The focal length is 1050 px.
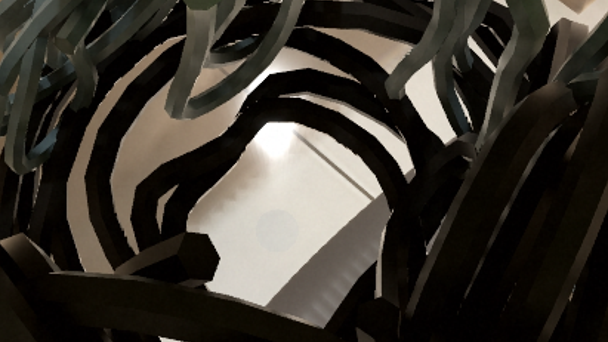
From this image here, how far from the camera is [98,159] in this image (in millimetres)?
132

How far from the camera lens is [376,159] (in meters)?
0.14

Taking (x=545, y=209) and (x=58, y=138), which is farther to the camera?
(x=58, y=138)

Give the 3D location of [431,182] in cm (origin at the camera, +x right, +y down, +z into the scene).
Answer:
(1.6, 0.2, 13.4)

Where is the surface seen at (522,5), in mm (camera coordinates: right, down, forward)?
(15, -11, 74)

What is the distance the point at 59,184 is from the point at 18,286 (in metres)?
0.07

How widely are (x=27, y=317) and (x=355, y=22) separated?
0.08 metres

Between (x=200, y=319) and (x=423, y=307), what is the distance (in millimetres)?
22

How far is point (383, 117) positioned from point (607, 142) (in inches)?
2.55

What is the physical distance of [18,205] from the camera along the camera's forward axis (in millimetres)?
138

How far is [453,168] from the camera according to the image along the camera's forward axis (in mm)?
133

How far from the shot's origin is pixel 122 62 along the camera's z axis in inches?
5.33

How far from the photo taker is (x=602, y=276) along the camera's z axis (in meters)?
0.08

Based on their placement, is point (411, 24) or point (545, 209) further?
point (411, 24)

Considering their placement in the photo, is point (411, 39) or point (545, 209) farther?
point (411, 39)

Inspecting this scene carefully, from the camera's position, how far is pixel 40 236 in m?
0.13

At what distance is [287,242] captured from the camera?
1012 mm

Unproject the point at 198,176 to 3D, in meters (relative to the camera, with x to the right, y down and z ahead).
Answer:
(-0.014, 0.001, 0.136)

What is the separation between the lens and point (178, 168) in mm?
133

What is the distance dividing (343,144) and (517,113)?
5.4 cm
